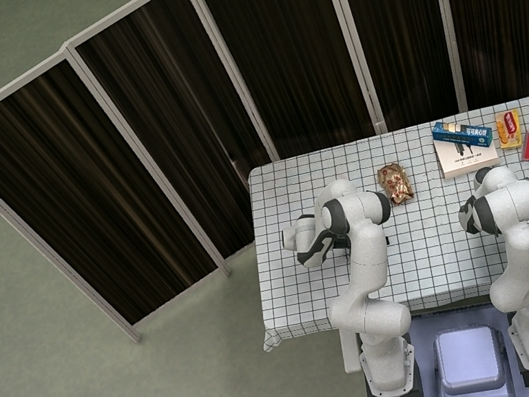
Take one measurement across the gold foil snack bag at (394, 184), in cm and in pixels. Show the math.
Actual size ~ 9.6 cm
Edge pixels: (384, 189), (407, 178)
Size in pixels = sqrt((407 - 384)**2 + (189 - 178)**2) = 25 px
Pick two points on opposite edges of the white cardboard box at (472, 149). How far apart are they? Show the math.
Actual size ~ 20.3 cm
Edge pixels: (439, 160), (493, 143)
Size in pixels = sqrt((493 - 439)**2 + (160 - 143)**2) = 57 px
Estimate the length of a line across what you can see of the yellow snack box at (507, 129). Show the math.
Actual size ~ 7.9 cm
Edge pixels: (498, 131), (519, 127)
Size in pixels = sqrt((519 - 498)**2 + (131 - 127)**2) = 21 px
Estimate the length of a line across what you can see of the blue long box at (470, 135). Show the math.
Actual size ~ 21.9 cm
Edge pixels: (432, 130), (493, 138)
Size in pixels = sqrt((493 - 432)**2 + (138 - 130)**2) = 62 px
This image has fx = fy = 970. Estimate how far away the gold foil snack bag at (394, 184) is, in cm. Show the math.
Depth = focal length * actual size / size in pixels = 970 * 9.6 / 25 = 372.5 cm
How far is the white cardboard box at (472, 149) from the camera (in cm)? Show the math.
Depth = focal length * actual size / size in pixels = 970 * 20.3 / 57 = 345.5 cm
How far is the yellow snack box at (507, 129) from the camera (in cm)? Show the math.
Depth = focal length * actual size / size in pixels = 970 * 7.9 / 21 = 364.9 cm
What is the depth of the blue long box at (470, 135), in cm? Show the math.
Depth = focal length * actual size / size in pixels = 970 * 21.9 / 62 = 342.6 cm
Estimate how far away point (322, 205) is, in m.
3.048
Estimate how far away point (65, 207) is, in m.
3.563
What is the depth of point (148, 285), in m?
4.190
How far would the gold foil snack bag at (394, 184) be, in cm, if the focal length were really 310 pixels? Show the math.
Depth = focal length * actual size / size in pixels = 310 * 9.6 / 25 = 119.0 cm
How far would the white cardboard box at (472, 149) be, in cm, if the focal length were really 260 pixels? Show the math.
Depth = focal length * actual size / size in pixels = 260 * 20.3 / 57 = 92.6 cm
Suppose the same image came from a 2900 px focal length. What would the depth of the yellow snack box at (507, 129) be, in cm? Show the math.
Depth = focal length * actual size / size in pixels = 2900 * 7.9 / 21 = 1091.0 cm
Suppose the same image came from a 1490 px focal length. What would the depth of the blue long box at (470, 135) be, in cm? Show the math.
Depth = focal length * actual size / size in pixels = 1490 * 21.9 / 62 = 526.3 cm
